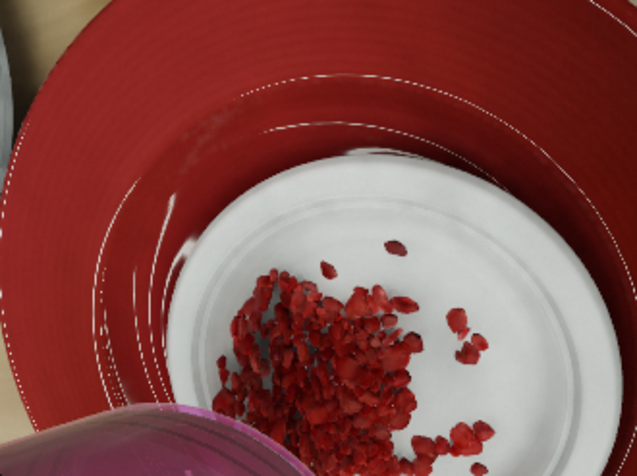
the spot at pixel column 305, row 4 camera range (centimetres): 13.4
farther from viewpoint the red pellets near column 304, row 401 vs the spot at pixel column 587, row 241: red pellets near column 304, row 401
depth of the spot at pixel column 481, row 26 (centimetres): 11.9
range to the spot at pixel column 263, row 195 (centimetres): 14.8
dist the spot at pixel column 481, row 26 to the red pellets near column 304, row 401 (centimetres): 12.5
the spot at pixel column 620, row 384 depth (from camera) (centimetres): 12.1
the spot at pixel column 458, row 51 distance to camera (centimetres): 12.4
